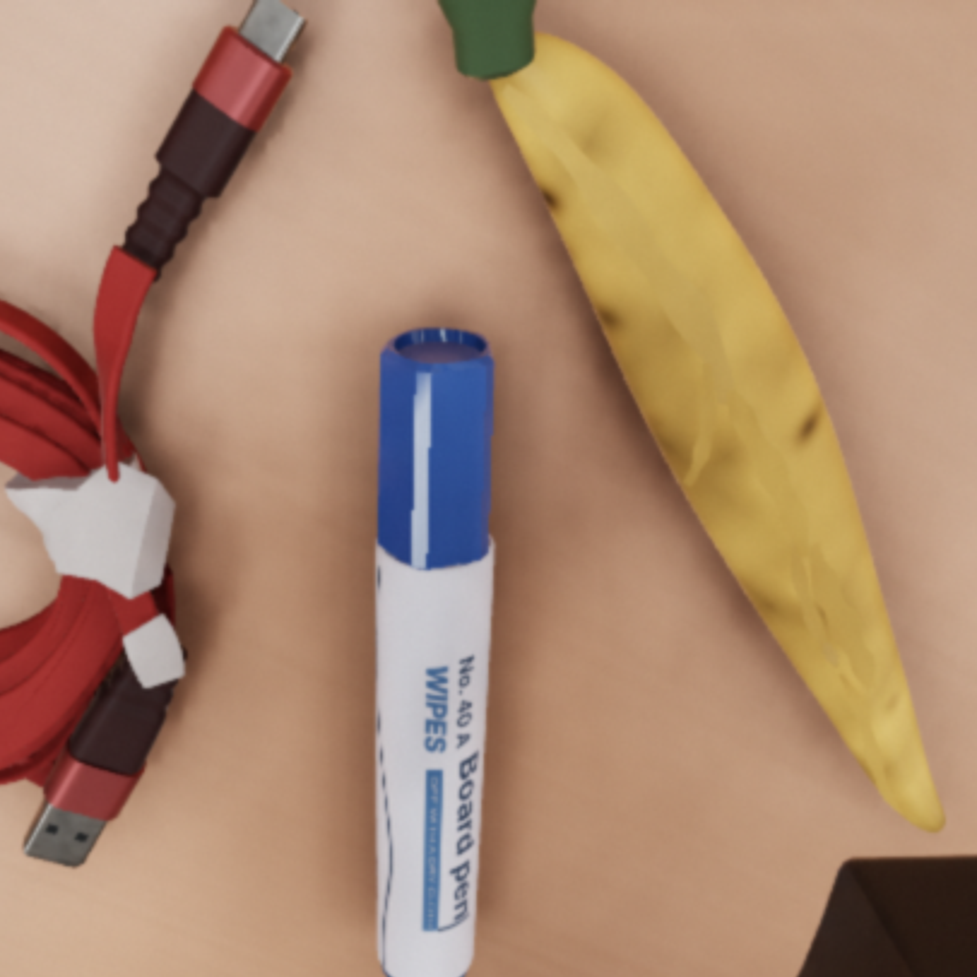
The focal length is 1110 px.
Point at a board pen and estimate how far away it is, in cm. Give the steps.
Position in the image: (424, 893)
Edges: (376, 766), (483, 766)
Apparent size = 483 - 376 = 107 px
True size ≈ 1.8 cm
Distance from the camera = focal length · true size / apparent size = 1110 · 1.8 / 107 = 18.7 cm
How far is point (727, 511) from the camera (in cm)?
15.9
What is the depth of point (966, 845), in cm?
21.3
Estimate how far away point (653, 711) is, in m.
0.197
